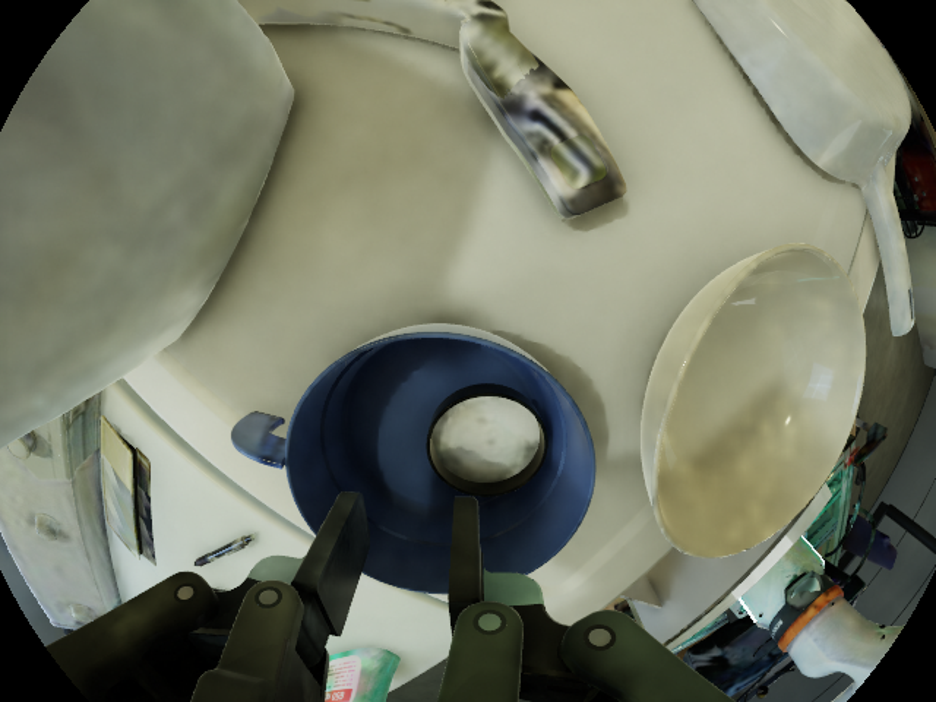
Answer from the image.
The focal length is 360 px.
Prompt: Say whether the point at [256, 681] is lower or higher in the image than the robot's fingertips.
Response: In the image, the point at [256, 681] appears lower than the robot's fingertips.

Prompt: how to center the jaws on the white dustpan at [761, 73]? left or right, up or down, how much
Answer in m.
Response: Pointing the fingers straight at the white dustpan at [761, 73] calls for a shift of 0.179 m to the right and 0.196 m up.

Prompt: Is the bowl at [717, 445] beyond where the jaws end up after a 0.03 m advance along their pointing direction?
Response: yes

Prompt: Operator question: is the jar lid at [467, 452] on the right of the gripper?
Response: yes

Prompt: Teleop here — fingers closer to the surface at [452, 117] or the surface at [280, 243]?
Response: From the fingertips, the nearer of the surface at [452, 117] and the surface at [280, 243] is the surface at [280, 243].

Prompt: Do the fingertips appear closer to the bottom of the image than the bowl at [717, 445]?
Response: Yes.

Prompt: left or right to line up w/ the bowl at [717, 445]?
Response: Relative to the gripper, the bowl at [717, 445] is on the right.

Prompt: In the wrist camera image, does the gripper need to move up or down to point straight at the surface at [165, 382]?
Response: For the fingers to point right at the surface at [165, 382], the wrist-cam view says move up.

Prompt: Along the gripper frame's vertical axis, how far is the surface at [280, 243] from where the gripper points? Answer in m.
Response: The up/down move of the end effector in its own frame that lines it up with the surface at [280, 243] is 0.086 m up.

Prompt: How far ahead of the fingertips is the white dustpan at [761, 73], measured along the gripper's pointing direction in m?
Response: The forward offset of the white dustpan at [761, 73] from the gripper's fingertips along the tool axis is 0.054 m.

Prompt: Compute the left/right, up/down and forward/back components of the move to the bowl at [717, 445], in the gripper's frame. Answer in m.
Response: Measured from the fingertips in the gripper's own frame, the bowl at [717, 445] lies 0.154 m to the right, 0.016 m down and 0.060 m forward.

